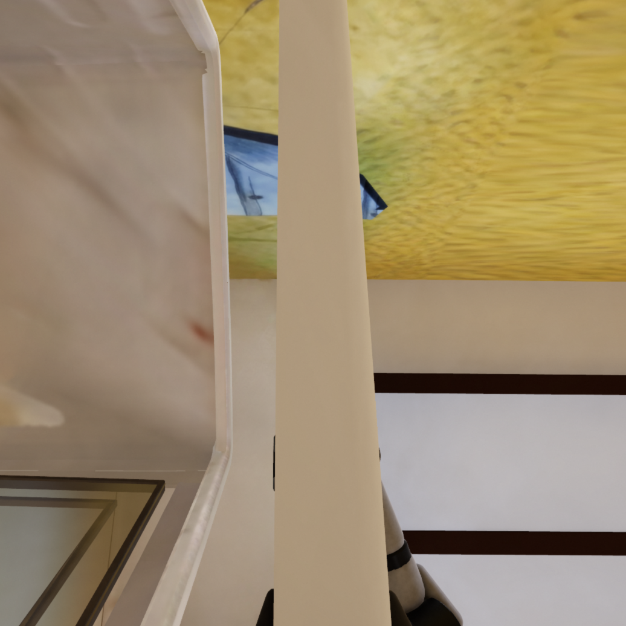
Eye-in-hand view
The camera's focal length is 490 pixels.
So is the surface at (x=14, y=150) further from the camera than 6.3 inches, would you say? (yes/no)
Yes.
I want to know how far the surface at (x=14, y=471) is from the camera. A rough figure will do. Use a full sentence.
The image puts the surface at (x=14, y=471) at a depth of 14 inches.
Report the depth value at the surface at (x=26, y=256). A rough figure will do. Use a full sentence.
The image puts the surface at (x=26, y=256) at a depth of 14 inches.
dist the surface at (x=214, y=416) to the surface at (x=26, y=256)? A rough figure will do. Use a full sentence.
The surface at (x=214, y=416) and the surface at (x=26, y=256) are 7 inches apart.
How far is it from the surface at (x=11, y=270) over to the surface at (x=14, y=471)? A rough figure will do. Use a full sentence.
The real-world distance between the surface at (x=11, y=270) and the surface at (x=14, y=471) is approximately 6 inches.
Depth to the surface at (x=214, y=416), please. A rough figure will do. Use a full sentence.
The surface at (x=214, y=416) appears at a camera distance of 15 inches.
